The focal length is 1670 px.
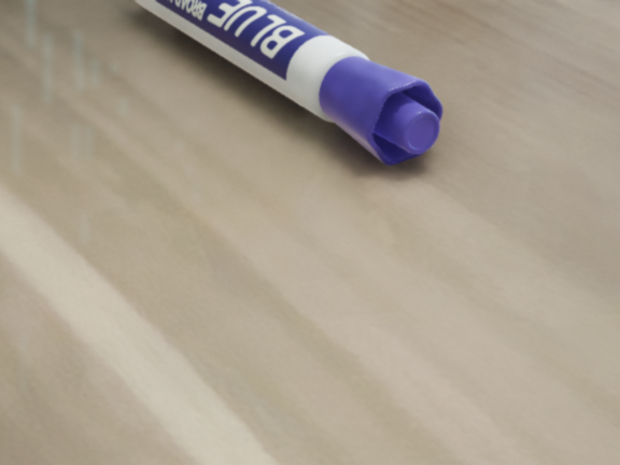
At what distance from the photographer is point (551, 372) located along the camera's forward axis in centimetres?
29.1

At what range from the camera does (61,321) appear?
0.312 m

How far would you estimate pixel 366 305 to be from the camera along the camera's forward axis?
312 millimetres

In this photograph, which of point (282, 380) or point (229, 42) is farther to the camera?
point (229, 42)

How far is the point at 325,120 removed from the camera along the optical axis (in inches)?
14.86

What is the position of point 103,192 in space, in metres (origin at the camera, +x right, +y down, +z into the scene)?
(-0.044, -0.009, 0.356)

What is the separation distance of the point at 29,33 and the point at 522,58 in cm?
12.8

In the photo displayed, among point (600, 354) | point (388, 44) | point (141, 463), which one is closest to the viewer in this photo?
point (141, 463)

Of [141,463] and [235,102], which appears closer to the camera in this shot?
[141,463]

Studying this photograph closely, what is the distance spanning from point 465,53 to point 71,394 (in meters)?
0.162

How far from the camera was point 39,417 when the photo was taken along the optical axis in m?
0.285

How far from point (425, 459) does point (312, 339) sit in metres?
0.041

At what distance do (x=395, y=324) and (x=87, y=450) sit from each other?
0.063m

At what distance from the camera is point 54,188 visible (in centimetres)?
35.8

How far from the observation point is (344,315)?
310 mm

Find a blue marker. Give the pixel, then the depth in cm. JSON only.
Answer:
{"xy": [249, 39], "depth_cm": 39.2}

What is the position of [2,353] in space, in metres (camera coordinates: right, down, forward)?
(-0.056, 0.022, 0.303)

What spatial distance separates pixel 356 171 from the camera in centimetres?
36.0
